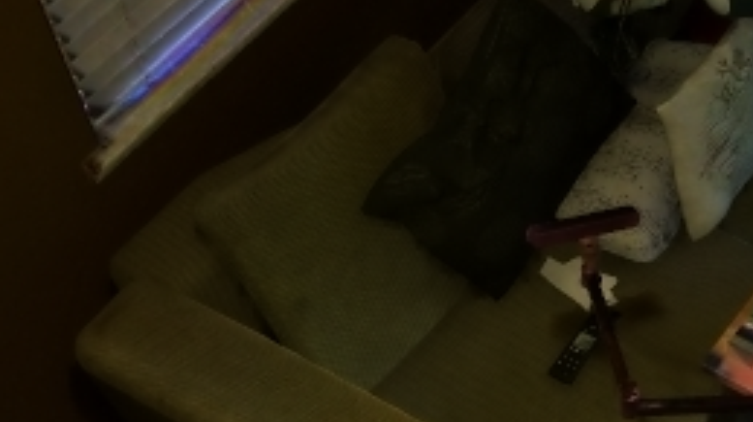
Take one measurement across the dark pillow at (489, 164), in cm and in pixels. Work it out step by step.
True size: about 49.9 cm
Opposite edges: (431, 252), (575, 35)
Size in the image = sqrt((575 - 431)^2 + (252 - 35)^2) = 260 px
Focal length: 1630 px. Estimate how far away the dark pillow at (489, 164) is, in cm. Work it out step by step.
Depth = focal length * true size / size in the image = 1630 * 49.9 / 260 = 312.8 cm
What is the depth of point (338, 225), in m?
3.042
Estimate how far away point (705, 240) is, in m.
3.416
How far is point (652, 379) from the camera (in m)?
3.226
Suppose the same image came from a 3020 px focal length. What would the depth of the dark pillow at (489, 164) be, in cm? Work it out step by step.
Depth = focal length * true size / size in the image = 3020 * 49.9 / 260 = 579.6 cm
